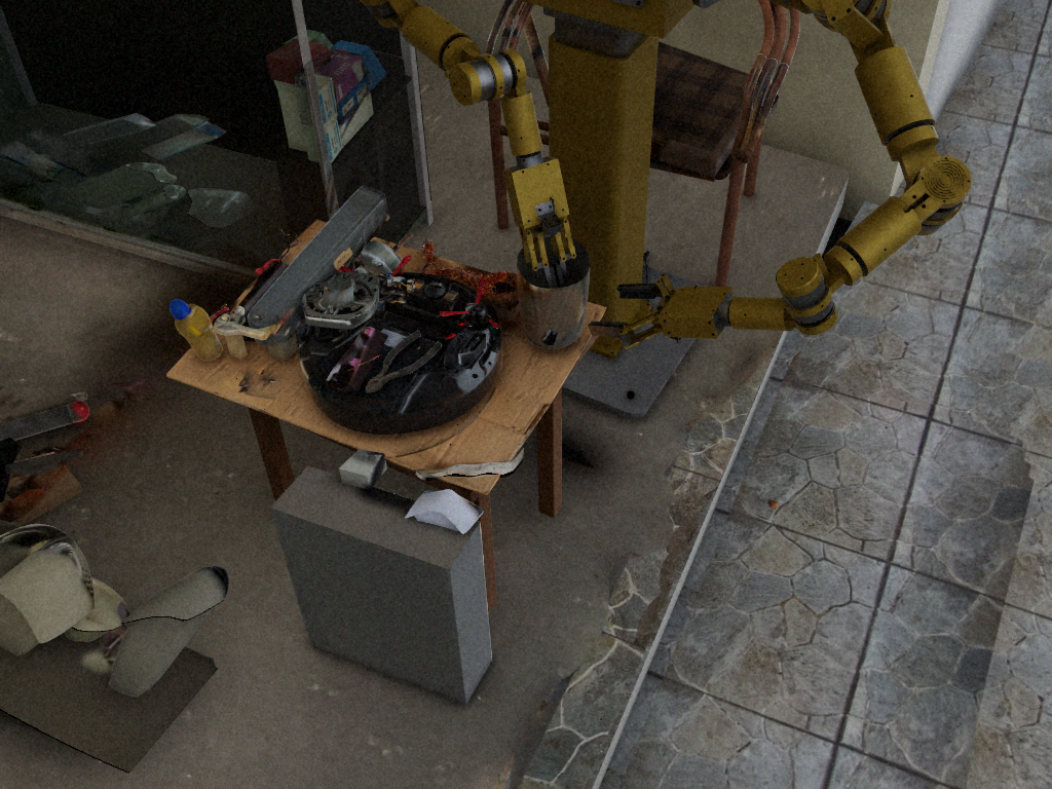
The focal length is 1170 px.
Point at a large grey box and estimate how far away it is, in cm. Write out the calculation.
Pixel: (439, 623)
Edges: (282, 551), (488, 618)
Size in the image = √((488 - 282)² + (618 - 551)²) = 217 px
True size ≈ 35.9 cm
Distance = focal length · true size / size in the image = 1170 · 35.9 / 217 = 193.6 cm
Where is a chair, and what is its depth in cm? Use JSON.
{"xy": [736, 161], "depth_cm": 249.1}
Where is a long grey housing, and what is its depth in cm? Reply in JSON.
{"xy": [317, 258], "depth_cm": 200.6}
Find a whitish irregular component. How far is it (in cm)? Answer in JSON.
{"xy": [235, 332], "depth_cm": 194.4}
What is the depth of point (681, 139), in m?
2.52
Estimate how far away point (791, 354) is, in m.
2.73
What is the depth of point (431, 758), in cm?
197.7
